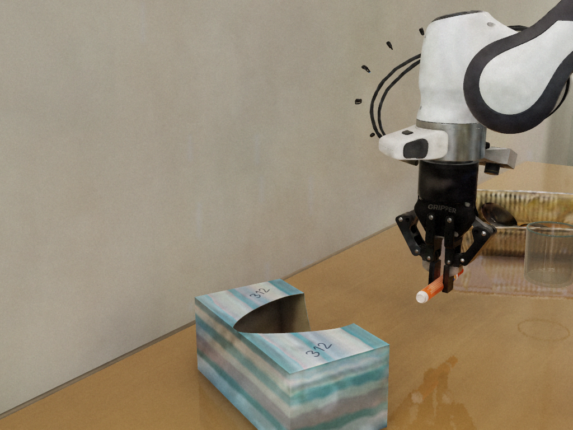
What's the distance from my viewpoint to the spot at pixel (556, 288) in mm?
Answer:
1137 mm.
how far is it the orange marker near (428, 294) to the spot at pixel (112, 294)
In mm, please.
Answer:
404 mm.
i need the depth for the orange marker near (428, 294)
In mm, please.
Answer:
916 mm.
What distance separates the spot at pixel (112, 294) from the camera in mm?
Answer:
919 mm.
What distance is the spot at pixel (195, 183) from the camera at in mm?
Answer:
1013 mm.
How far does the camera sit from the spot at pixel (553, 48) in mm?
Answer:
733 mm.
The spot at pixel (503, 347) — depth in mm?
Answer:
936 mm.
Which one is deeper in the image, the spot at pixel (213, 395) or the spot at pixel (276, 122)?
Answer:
The spot at pixel (276, 122).
